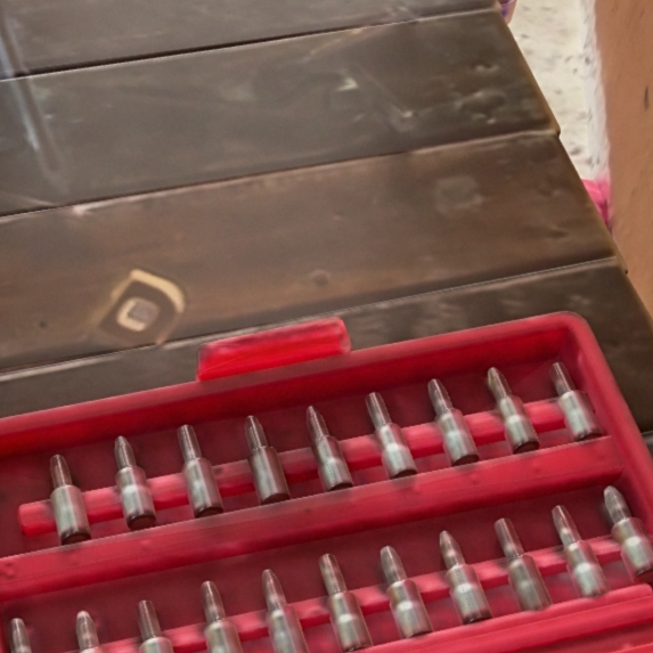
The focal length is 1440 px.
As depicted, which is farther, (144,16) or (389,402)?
(144,16)

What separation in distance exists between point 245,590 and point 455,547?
0.07m

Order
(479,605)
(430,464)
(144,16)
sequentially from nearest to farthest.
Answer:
(479,605), (430,464), (144,16)

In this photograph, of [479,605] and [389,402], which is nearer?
[479,605]

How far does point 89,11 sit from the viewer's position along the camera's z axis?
25.92 inches

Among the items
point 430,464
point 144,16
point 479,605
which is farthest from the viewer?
point 144,16

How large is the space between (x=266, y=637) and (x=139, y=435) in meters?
0.09

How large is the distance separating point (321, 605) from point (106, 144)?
23.7 centimetres

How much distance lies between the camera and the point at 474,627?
463mm

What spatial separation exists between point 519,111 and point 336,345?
0.570 ft

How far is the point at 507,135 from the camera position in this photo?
62.9 centimetres

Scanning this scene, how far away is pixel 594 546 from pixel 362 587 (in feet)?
0.27

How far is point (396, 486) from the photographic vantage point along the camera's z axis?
495mm

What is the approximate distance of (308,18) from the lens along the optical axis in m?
0.67

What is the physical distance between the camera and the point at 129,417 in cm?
50.3

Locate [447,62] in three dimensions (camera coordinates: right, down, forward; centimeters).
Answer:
(5.4, -11.8, 65.4)

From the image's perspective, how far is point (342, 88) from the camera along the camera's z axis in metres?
0.64

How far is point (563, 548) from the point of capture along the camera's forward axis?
491mm

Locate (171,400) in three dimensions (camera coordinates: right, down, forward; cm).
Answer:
(-5.4, 2.6, 50.5)

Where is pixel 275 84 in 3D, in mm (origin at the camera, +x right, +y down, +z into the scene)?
(-23, -105, 638)

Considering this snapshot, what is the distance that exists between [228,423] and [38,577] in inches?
3.62

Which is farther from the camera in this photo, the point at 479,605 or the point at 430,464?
the point at 430,464

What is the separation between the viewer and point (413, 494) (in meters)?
0.49
